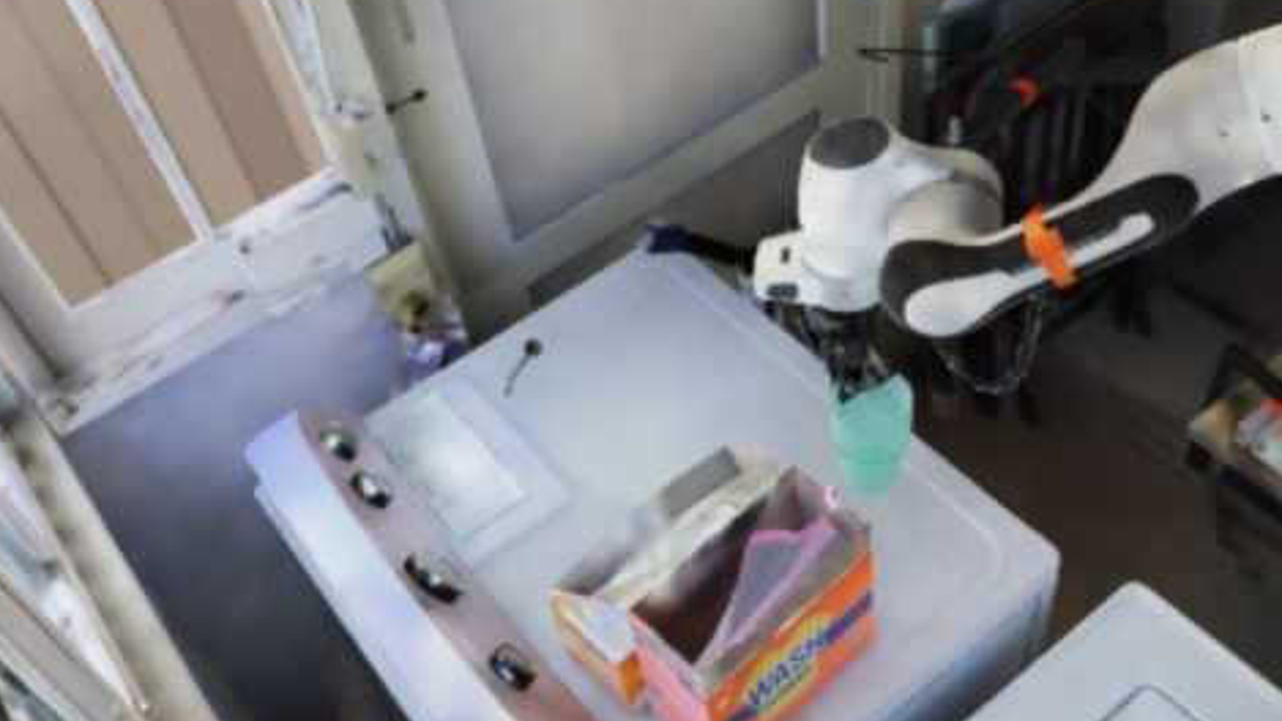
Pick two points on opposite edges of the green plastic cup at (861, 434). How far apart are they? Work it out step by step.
Actual size ≈ 8.0 cm
Endpoints: (831, 434), (909, 434)
Size in pixels = 909 − 831 = 78 px
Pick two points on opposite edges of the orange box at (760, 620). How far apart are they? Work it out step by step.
Actual size ≈ 26.3 cm
Endpoints: (647, 500), (822, 686)
Size in pixels = √((822 − 647)² + (686 − 500)²) = 255 px
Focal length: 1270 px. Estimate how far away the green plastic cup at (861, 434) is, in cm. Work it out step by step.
Distance = focal length × actual size / size in pixels = 1270 × 8.0 / 78 = 130.3 cm
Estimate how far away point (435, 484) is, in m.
1.573
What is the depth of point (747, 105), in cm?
200.7
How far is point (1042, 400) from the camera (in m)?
2.651
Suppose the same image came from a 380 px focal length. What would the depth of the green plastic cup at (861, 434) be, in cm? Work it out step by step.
Distance = focal length × actual size / size in pixels = 380 × 8.0 / 78 = 39.0 cm
